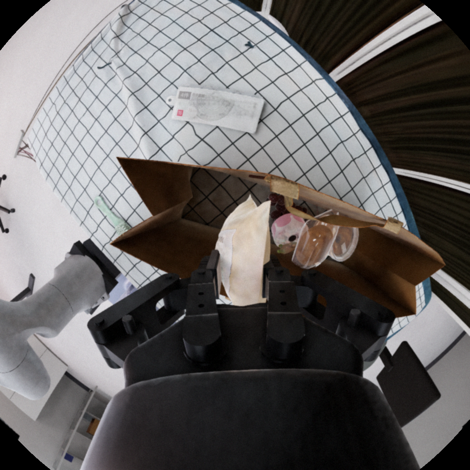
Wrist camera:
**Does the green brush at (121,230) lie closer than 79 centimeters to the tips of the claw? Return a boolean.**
True

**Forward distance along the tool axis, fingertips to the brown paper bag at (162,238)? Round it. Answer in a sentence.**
The brown paper bag at (162,238) lies ahead of the gripper tips, along the gripper axis, by 11 centimeters.

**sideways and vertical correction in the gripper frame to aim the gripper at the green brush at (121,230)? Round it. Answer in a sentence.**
Aligning the claw with the green brush at (121,230) in the gripper's frame takes 27 centimeters to the left and 5 centimeters down.

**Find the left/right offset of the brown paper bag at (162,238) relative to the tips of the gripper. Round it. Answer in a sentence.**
In the left-right direction, the brown paper bag at (162,238) is displaced from the claw by 10 centimeters to the left.

